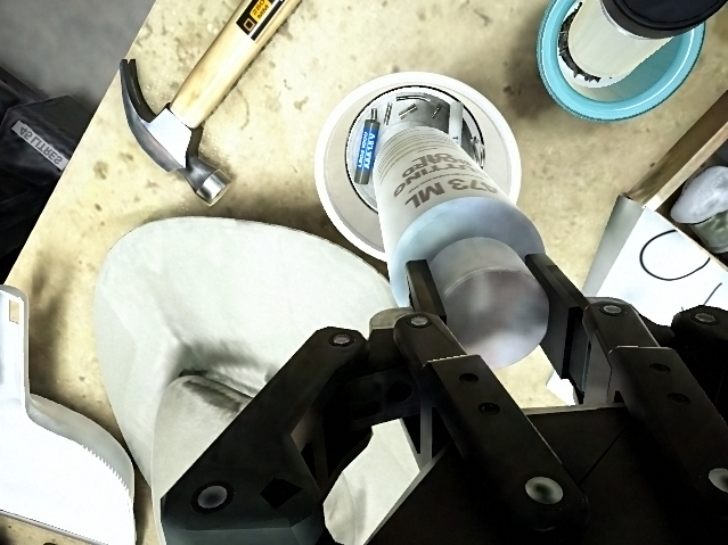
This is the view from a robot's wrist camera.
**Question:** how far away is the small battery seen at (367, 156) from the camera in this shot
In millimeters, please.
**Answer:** roughly 373mm

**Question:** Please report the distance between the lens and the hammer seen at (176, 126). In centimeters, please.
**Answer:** roughly 37.3cm

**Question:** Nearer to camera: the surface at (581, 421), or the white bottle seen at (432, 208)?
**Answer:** the surface at (581, 421)

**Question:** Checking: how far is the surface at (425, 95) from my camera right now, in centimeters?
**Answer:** roughly 36.3cm

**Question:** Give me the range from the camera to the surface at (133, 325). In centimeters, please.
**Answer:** roughly 44.4cm

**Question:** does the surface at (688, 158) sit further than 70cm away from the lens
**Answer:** no

